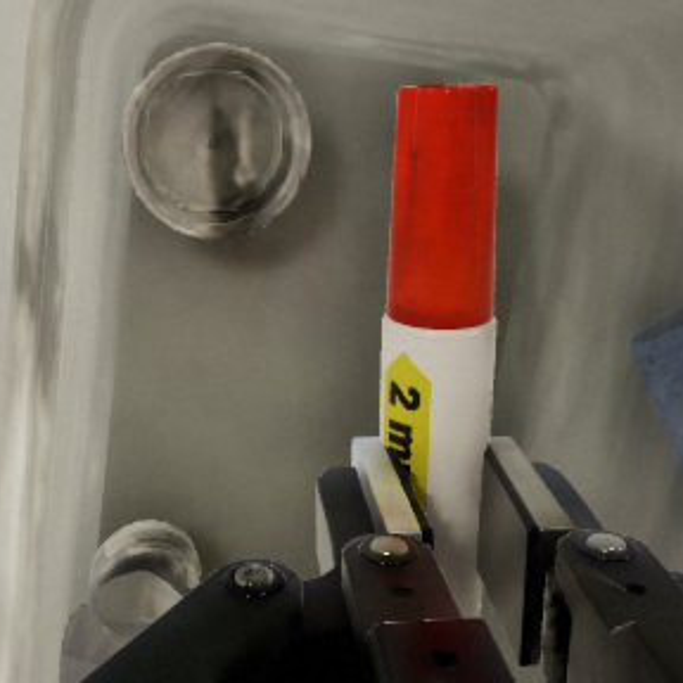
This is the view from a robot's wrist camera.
Shift needed to aim at the clear cap near 214,110, excluding any forward motion? Tell me briefly. Answer: The offset is 1.5 inches left and 2.5 inches up.
camera to the clear cap near 214,110 distance pls
Tell me briefly. Answer: 6.4 inches, roughly.
